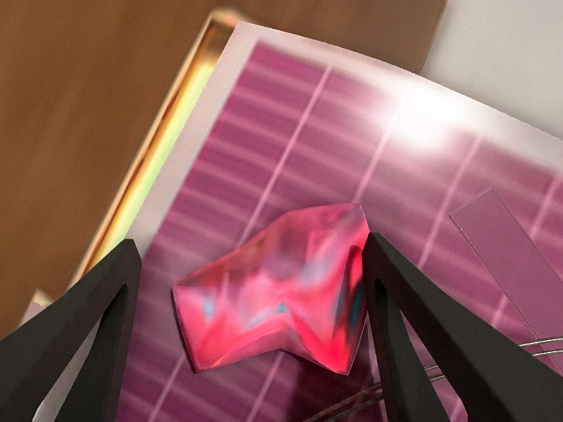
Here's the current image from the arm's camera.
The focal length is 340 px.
**Question:** What's the z-distance of the crumpled pink material at (298, 260) from the camera? Report lengths in mm.
**Answer:** 118

**Question:** Compute the depth of the clear ruler at (545, 302) in camera coordinates. Report lengths in mm.
**Answer:** 126

**Question:** depth from camera for point (417, 107)
Report lengths in mm.
**Answer:** 138

